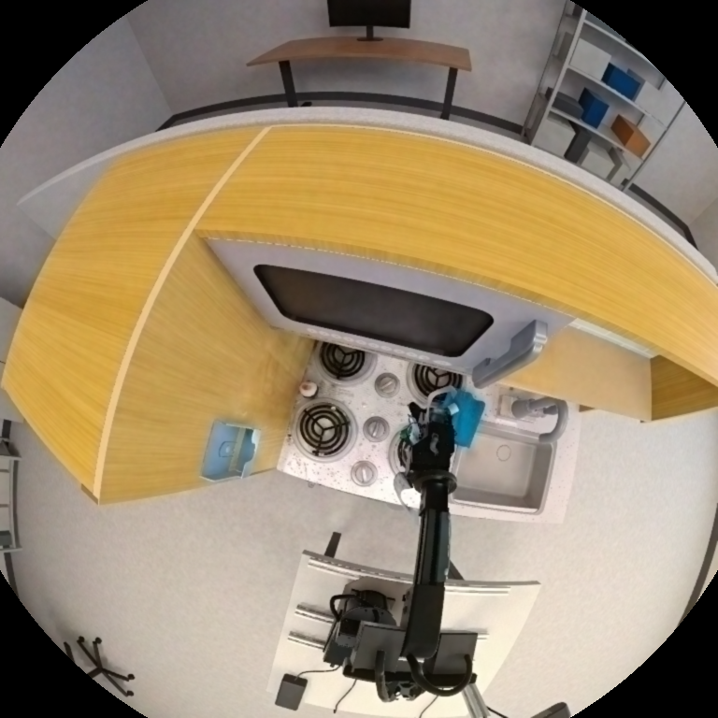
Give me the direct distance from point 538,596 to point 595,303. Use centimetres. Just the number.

159.2

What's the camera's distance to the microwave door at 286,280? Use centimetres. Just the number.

26.1

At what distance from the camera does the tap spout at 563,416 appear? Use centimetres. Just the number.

38.0

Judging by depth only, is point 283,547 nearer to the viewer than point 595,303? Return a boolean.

False

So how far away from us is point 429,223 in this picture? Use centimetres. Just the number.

17.6

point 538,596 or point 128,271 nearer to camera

point 128,271

